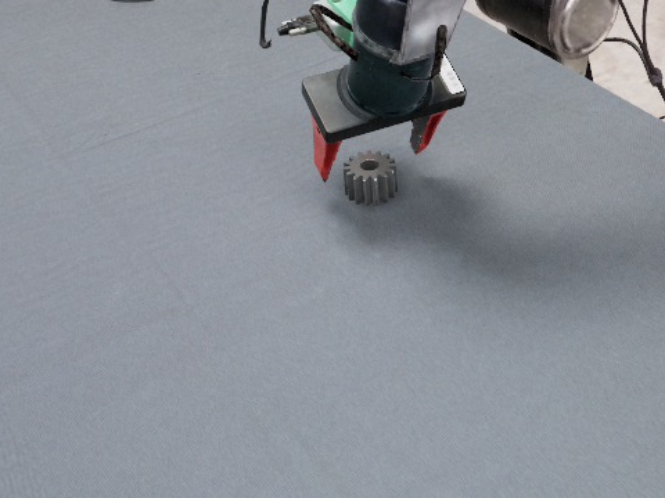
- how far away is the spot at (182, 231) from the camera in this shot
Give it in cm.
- Roughly 81.4 cm.
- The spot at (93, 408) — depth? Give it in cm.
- Roughly 67.3 cm.
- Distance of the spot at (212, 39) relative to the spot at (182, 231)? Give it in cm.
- Roughly 32.4 cm.
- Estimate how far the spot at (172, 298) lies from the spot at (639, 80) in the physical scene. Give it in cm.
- Roughly 215.6 cm.
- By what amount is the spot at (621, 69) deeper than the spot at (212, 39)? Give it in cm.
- Roughly 163.4 cm.
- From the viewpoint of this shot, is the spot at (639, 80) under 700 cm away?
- Yep.
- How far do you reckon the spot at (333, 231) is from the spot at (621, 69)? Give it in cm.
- Roughly 210.1 cm.
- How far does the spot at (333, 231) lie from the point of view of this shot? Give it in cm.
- Roughly 79.7 cm.
